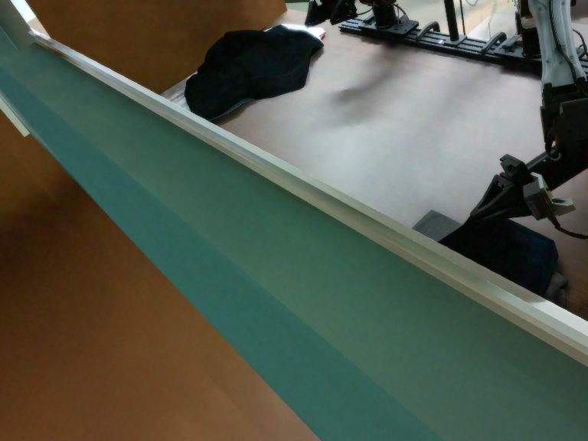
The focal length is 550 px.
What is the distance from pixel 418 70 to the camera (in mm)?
1500

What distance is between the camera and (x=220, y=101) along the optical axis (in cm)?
167.1

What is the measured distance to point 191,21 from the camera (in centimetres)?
188.0

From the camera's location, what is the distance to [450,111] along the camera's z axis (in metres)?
1.327

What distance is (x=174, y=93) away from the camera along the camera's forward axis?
73.47 inches

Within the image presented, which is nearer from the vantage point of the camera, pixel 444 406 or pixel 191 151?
pixel 444 406

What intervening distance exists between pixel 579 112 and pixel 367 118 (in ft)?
2.271

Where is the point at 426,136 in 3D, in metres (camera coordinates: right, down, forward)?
(0.309, -0.196, 1.293)

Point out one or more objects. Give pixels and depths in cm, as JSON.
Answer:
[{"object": "black clothes", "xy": [272, 60], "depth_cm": 175.8}]

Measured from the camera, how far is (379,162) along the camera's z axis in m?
1.286

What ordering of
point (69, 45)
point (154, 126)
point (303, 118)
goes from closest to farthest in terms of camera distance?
1. point (154, 126)
2. point (303, 118)
3. point (69, 45)

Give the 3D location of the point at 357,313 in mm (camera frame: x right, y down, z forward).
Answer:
(64, 95, 565)

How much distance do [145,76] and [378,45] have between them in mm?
778

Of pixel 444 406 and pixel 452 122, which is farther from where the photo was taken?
pixel 452 122

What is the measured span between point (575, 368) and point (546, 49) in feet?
2.010

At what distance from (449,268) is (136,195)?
701 millimetres

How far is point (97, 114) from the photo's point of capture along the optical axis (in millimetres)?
1139

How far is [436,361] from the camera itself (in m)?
0.498
